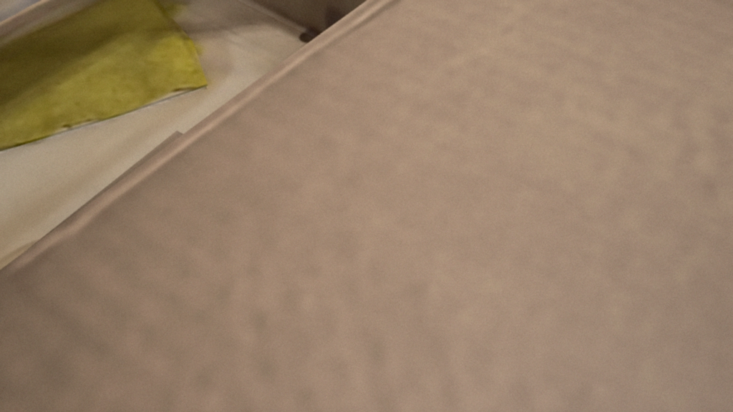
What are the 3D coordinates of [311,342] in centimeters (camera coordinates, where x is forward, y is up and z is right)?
(15.6, -2.5, -1.0)

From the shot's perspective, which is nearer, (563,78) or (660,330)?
(660,330)

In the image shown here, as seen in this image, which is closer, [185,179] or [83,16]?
[185,179]

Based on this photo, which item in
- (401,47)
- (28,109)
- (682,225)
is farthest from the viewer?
(28,109)

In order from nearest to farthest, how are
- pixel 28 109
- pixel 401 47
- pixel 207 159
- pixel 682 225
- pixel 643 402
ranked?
pixel 643 402 → pixel 682 225 → pixel 207 159 → pixel 401 47 → pixel 28 109

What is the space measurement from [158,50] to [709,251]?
483 millimetres

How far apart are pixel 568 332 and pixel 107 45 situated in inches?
19.86

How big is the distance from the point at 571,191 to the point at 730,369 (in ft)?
0.16

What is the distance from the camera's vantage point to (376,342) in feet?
0.51

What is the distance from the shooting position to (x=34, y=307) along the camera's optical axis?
165mm

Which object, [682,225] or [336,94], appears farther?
[336,94]

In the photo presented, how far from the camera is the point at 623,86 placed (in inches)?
7.96

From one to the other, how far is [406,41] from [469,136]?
0.04 m

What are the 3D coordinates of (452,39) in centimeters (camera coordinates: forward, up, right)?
(21.8, 4.3, 2.2)

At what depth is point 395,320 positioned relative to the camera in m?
0.16

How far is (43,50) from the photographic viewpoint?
23.13 inches

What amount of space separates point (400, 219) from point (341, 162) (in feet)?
0.07

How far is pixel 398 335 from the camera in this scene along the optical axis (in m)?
0.16

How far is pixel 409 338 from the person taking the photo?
15.6cm

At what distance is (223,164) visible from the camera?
190 mm

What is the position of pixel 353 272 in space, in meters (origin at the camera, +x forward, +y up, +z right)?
(0.167, -0.013, -0.002)

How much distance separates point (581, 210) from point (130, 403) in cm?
9.7

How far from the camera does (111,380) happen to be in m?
0.15
